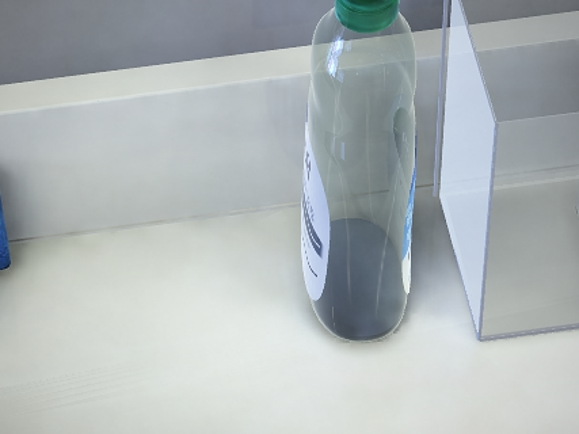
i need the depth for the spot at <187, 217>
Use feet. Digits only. 4.7
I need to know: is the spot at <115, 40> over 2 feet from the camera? Yes.
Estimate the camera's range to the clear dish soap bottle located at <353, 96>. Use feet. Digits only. 4.1
